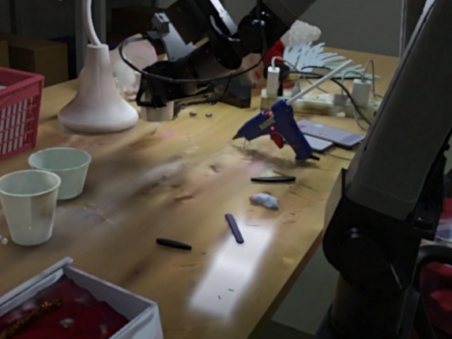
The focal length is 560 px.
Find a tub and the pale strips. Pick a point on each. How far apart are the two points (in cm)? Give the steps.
Tub: pixel (35, 201), depth ≈ 63.9 cm
Pale strips: pixel (310, 64), depth ≈ 163.6 cm
Difference across the image ≈ 57.5 cm
Depth difference = 163.6 - 63.9 = 99.7 cm
Total distance = sqrt(difference across the image^2 + depth difference^2) = sqrt(57.5^2 + 99.7^2) = 115.1 cm
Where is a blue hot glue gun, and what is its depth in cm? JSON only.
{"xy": [278, 119], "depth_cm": 95.6}
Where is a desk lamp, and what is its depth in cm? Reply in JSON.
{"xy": [103, 105], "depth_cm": 105.1}
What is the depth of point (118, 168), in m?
0.899
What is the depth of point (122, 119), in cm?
105.8
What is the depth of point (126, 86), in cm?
124.9
